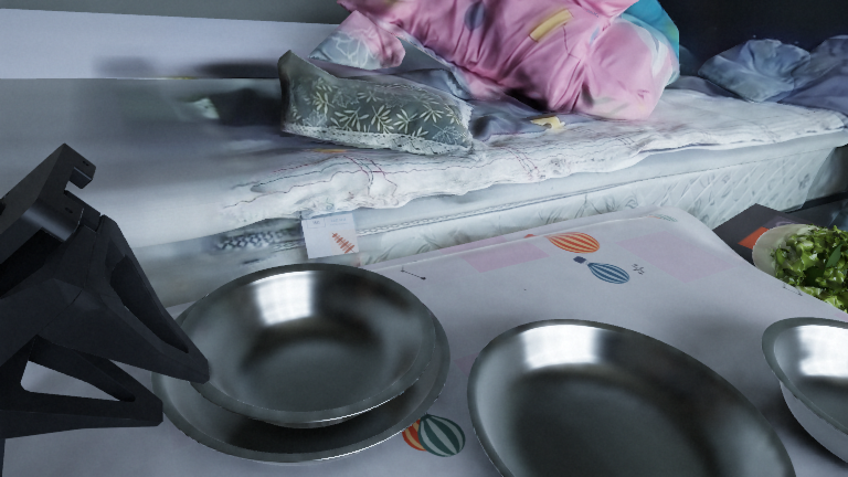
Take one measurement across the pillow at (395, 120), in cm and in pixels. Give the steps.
Physical size ≈ 24.8 cm
Edge pixels: (281, 89), (471, 142)
Apparent size = √((471 − 281)² + (142 − 89)²) = 197 px
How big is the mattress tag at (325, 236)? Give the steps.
Physical size ≈ 5.2 cm
Edge pixels: (304, 239), (355, 232)
Apparent size = √((355 − 304)² + (239 − 232)²) = 51 px
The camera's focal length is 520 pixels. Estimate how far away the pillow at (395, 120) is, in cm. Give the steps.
Depth = focal length × physical size ÷ apparent size = 520 × 24.8 ÷ 197 = 65.5 cm
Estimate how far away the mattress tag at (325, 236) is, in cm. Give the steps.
Depth = focal length × physical size ÷ apparent size = 520 × 5.2 ÷ 51 = 53.0 cm
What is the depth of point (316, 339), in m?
0.389
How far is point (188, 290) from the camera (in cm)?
53.1
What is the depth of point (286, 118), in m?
0.634
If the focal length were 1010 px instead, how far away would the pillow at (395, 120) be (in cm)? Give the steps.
Depth = focal length × physical size ÷ apparent size = 1010 × 24.8 ÷ 197 = 127.1 cm
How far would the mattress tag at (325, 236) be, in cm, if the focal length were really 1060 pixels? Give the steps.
Depth = focal length × physical size ÷ apparent size = 1060 × 5.2 ÷ 51 = 108.1 cm
